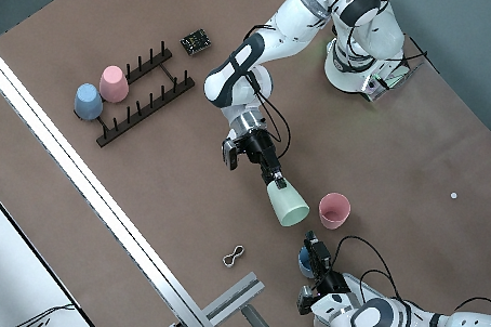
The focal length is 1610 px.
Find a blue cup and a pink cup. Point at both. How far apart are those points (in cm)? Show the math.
Blue cup: at (88, 106), depth ~ 438.4 cm
Pink cup: at (334, 207), depth ~ 433.9 cm
Offset in the image plane ~ 72.1 cm
Depth offset = 438.4 - 433.9 = 4.5 cm
Straight-line distance = sqrt(offset in the image plane**2 + depth offset**2) = sqrt(72.1**2 + 4.5**2) = 72.2 cm
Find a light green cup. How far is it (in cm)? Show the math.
Pixel: (290, 208)
Opposite edges: (273, 207), (299, 194)
Size in pixels = sqrt((299 - 273)**2 + (207 - 194)**2) = 29 px
Actual size ~ 7.2 cm
Depth = focal length * actual size / size in pixels = 1610 * 7.2 / 29 = 399.7 cm
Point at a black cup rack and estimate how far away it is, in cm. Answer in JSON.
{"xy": [140, 112], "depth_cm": 443.2}
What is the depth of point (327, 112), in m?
4.47
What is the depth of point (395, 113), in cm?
446.5
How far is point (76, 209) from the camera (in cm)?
437.5
